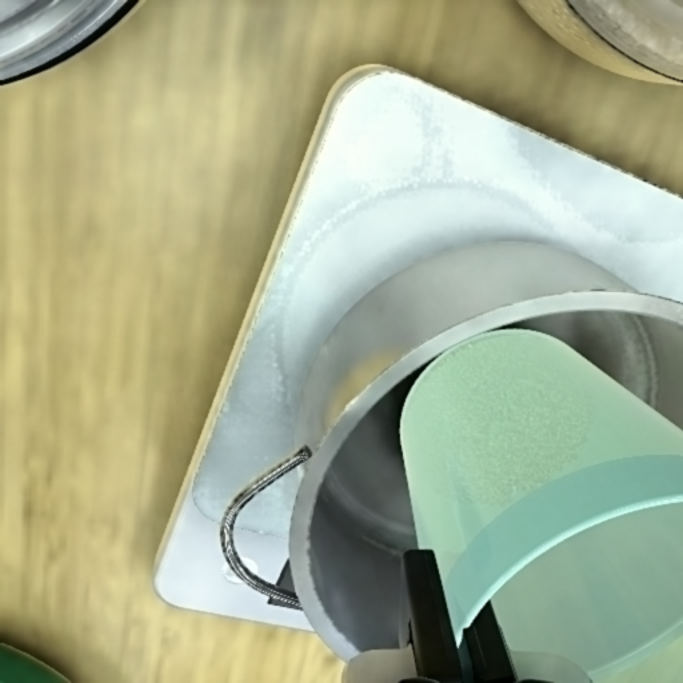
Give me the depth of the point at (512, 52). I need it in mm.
Maybe 188 millimeters.
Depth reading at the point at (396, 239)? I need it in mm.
The camera is 179 millimeters from the point at (396, 239).
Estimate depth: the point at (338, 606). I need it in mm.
I'd say 170 millimeters.
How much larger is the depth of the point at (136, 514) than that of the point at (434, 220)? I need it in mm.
62 millimeters farther.
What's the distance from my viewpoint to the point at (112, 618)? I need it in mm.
Approximately 260 millimeters.
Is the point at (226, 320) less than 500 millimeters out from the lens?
yes
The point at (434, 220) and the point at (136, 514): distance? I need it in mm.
152 millimeters or so.
